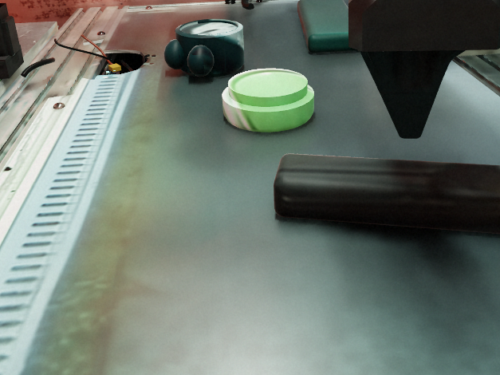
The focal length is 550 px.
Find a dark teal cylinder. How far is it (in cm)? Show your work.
Position in the image: (201, 58)
Edge pixels: (165, 48), (243, 48)
Size in the image = 243 − 165 = 78 px
True size ≈ 8.6 cm
Depth = focal length × true size / size in the image = 550 × 8.6 / 78 = 60.6 cm
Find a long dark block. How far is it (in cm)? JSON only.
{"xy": [380, 195], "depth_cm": 33.4}
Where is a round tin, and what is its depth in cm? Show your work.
Position in the image: (264, 101)
Edge pixels: (222, 100), (313, 100)
Size in the image = 313 − 222 = 91 px
True size ≈ 8.1 cm
Depth = focal length × true size / size in the image = 550 × 8.1 / 91 = 49.0 cm
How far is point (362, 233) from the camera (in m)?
0.341
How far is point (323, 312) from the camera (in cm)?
28.2
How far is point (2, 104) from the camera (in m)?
0.566
